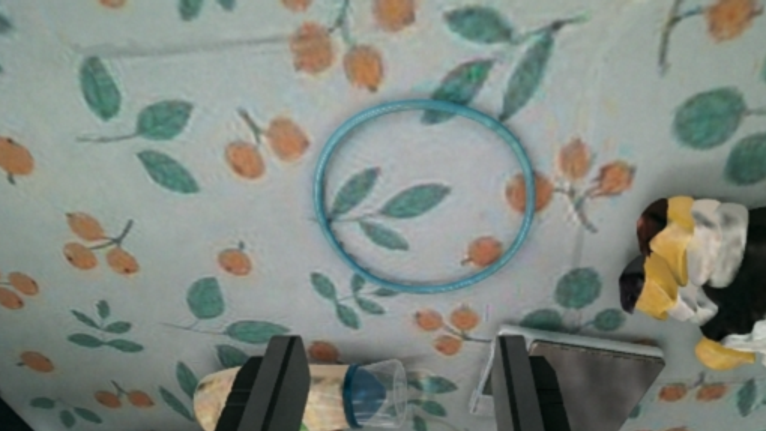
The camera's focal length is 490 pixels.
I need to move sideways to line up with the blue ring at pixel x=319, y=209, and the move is 6 centimetres to the left.
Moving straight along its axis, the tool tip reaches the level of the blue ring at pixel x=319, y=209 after 16 centimetres.
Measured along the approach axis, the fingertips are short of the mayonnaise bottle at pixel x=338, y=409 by 12 centimetres.
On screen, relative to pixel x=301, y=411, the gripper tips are higher.
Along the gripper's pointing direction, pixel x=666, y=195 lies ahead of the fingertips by 16 centimetres.
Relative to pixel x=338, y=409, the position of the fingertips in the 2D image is higher.
